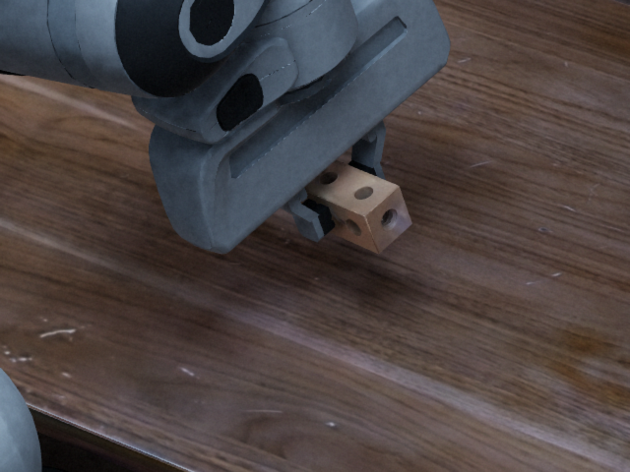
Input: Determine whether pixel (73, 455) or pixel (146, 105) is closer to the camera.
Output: I'd say pixel (146, 105).
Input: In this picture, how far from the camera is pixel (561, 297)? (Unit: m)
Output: Roughly 1.49 metres.
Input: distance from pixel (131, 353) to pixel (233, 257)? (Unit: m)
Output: That's roughly 0.09 metres.
